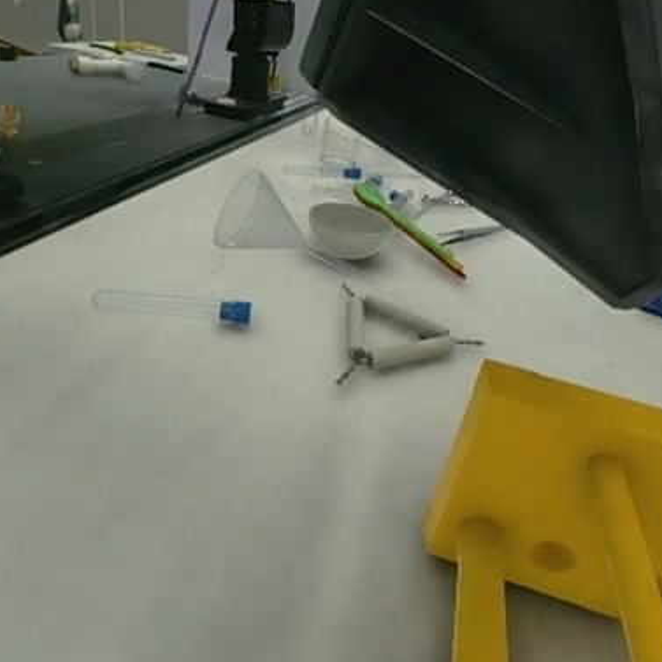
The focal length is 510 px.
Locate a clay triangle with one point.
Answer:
(394,315)

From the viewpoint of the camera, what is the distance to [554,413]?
0.14 metres

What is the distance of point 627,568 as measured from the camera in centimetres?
11.8

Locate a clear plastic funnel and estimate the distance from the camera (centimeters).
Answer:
(251, 227), 33.3 centimeters

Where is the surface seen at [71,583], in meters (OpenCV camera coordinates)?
(-0.079, 0.075, 0.159)

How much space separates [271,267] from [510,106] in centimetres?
26.5

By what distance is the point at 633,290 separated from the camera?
102 millimetres

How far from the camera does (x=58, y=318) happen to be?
0.27 meters

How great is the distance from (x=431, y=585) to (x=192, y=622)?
0.08m

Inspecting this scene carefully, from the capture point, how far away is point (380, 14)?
90 millimetres

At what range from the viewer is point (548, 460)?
0.15m

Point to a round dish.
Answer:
[366,227]

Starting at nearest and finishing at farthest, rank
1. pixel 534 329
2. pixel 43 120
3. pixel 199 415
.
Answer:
pixel 199 415, pixel 534 329, pixel 43 120

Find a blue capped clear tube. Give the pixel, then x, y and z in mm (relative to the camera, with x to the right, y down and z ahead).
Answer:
(187,306), at (-79, -15, 276)

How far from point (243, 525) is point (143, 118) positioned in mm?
617

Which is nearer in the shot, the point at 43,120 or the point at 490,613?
the point at 490,613

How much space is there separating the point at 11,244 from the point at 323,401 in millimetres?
258

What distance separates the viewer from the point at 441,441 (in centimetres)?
23.7

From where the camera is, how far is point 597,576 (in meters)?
0.17

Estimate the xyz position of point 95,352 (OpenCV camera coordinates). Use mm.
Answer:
(-115, 8, 249)
